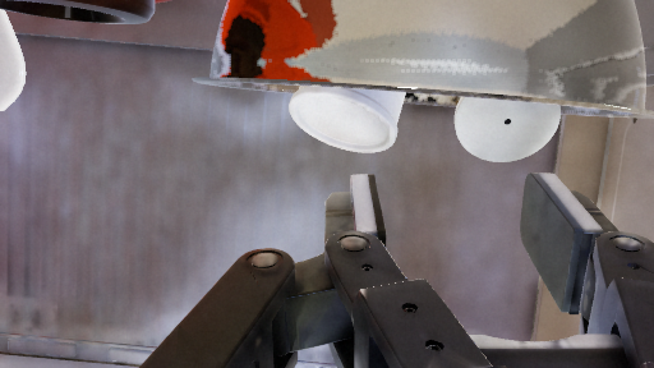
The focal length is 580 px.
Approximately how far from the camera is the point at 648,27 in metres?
0.28

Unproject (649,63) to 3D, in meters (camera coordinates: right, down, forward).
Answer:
(0.155, -0.058, 0.279)

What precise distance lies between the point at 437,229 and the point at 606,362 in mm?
271

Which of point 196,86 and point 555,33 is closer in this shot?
point 555,33

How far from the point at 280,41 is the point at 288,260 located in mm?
91

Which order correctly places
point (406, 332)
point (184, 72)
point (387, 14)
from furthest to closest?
point (184, 72)
point (387, 14)
point (406, 332)

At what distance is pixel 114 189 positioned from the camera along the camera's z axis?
1.188 feet

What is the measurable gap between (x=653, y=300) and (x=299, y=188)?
275mm

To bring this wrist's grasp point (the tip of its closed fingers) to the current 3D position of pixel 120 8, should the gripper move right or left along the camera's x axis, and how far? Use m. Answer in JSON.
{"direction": "left", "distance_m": 0.109}

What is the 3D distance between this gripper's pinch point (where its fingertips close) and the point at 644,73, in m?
0.10

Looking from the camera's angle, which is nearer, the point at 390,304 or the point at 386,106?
the point at 390,304

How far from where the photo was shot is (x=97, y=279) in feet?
1.22

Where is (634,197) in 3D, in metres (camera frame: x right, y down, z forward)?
(0.158, 0.007, 0.299)

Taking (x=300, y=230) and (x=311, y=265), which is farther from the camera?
(x=300, y=230)

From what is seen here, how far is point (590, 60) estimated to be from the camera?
0.574 feet

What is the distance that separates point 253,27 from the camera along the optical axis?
0.19 meters

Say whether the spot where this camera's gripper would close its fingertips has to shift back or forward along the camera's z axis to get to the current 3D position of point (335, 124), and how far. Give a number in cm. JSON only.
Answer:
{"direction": "forward", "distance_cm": 2.6}

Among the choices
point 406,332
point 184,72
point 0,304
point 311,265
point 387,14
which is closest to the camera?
point 406,332

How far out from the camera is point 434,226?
0.36 meters

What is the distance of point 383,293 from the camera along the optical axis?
9.7 centimetres

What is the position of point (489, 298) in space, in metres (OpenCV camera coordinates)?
(0.102, 0.072, 0.365)

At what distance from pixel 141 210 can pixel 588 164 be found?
0.891ft

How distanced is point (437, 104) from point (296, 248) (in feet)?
0.40

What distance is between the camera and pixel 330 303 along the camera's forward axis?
0.385ft

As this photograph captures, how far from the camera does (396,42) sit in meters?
0.17

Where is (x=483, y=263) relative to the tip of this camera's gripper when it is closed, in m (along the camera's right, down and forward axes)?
(0.063, 0.043, 0.193)

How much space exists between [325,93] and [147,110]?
0.21 m
